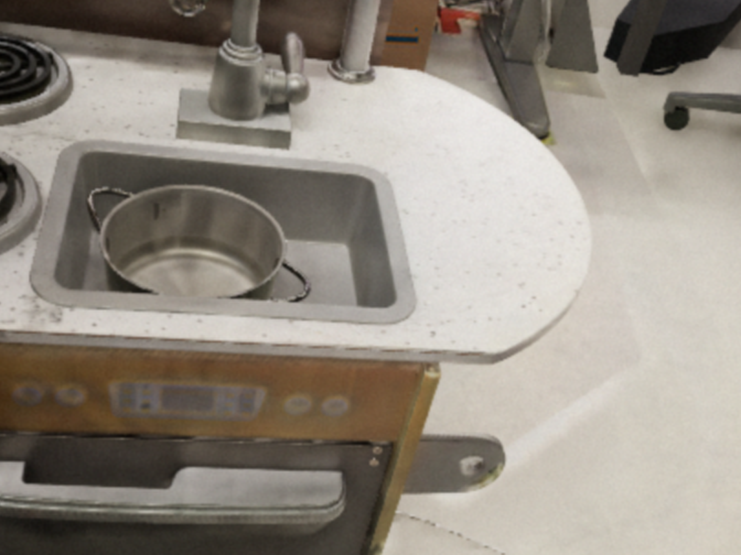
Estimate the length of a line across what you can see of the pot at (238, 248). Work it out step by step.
Physical size ≈ 13.1 cm
Edge pixels: (99, 235), (287, 246)
Size in the image = √((287 − 99)² + (246 − 235)²) = 188 px
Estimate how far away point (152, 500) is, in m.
0.655
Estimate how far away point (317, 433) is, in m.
0.678
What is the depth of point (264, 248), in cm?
73.2
